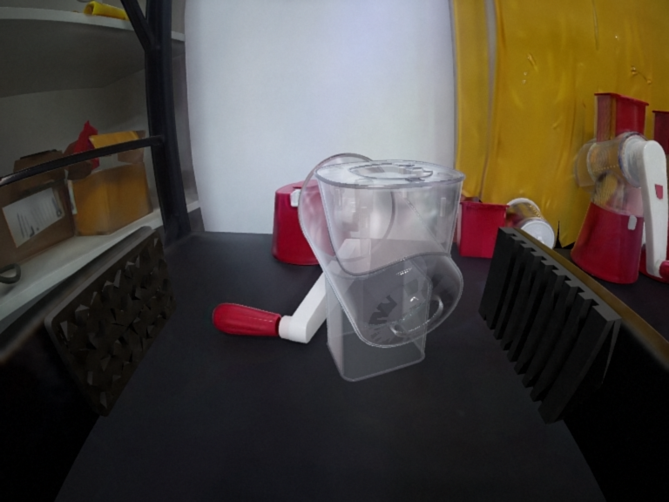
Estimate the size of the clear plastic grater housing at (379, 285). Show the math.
Actual size ≈ 15.1 cm
Endpoints: (377, 375), (382, 160)
Size in the image = sqrt((382 - 377)^2 + (375 - 160)^2) = 215 px
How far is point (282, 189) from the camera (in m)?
0.387
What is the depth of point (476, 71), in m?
0.342
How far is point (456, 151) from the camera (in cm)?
46.6
